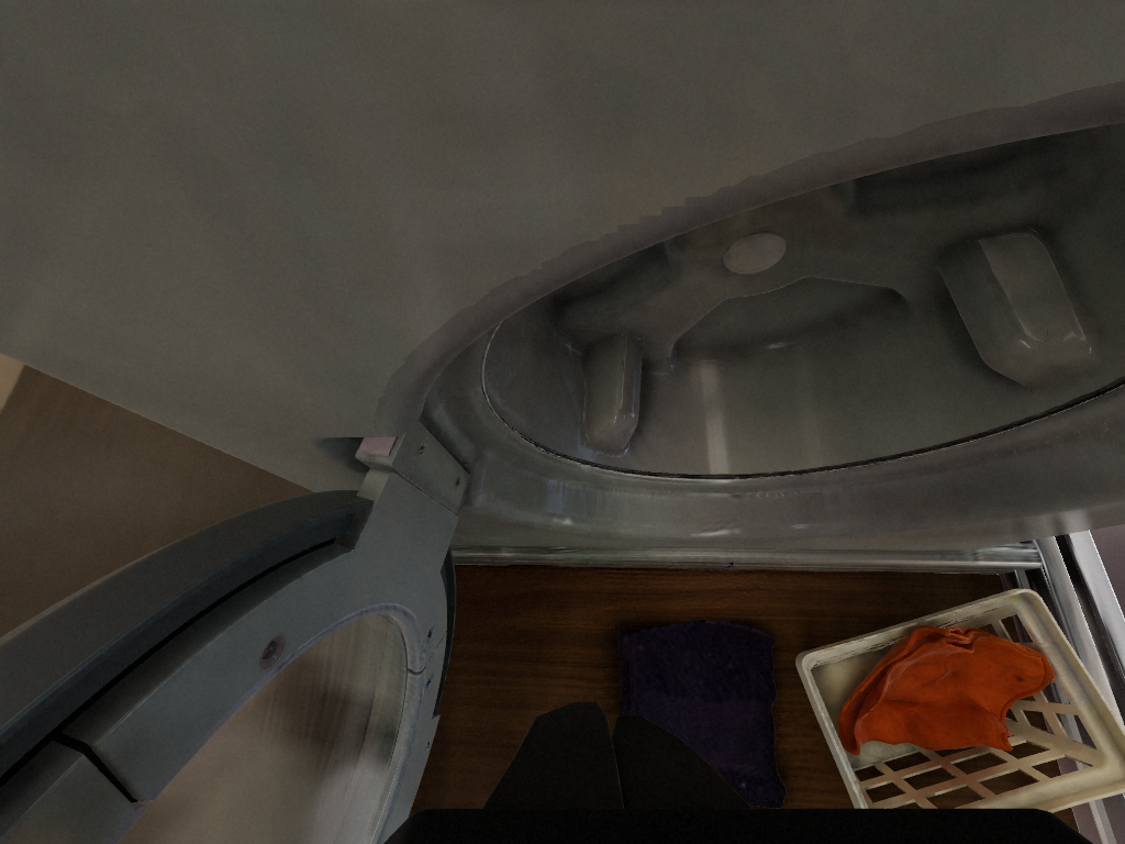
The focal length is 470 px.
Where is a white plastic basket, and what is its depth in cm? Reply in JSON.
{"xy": [832, 687], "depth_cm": 32.5}
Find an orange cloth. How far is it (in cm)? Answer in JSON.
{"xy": [909, 689], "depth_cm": 30.4}
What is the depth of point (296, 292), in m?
0.07
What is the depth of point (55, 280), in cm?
7.1
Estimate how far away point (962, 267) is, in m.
0.20
